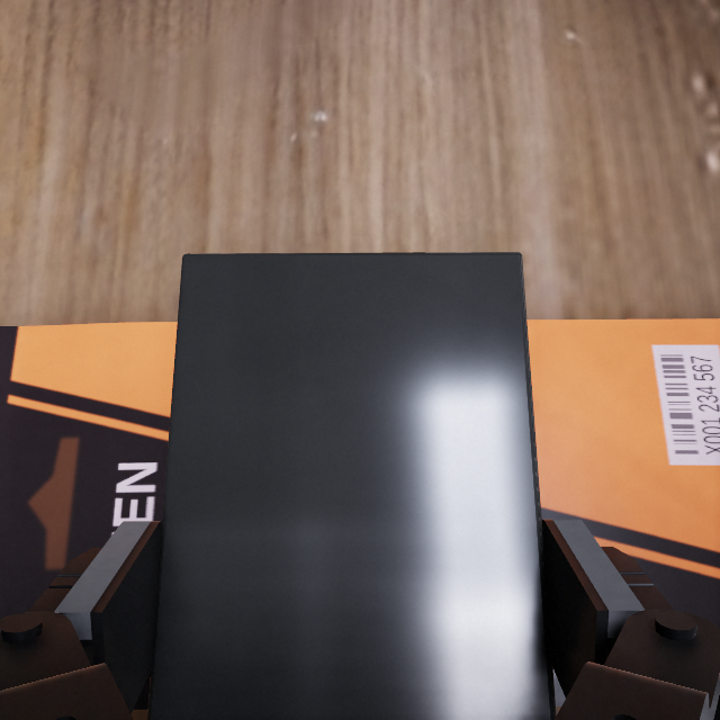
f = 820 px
1. Which has the larger distance to the camera, the surface at (411, 99) or the surface at (119, 489)? Reply in plain English.
The farther one is the surface at (411, 99).
2. From this vantage point, how far off is the surface at (56, 389)? Round it. Reply in plain English.
21 cm, roughly.
3. Let me know the depth of the surface at (81, 475). Round it. Reply in plain English.
Around 20 cm.
4. Camera-to-surface at (55, 293) range? Round it. Reply in plain English.
Roughly 22 cm.
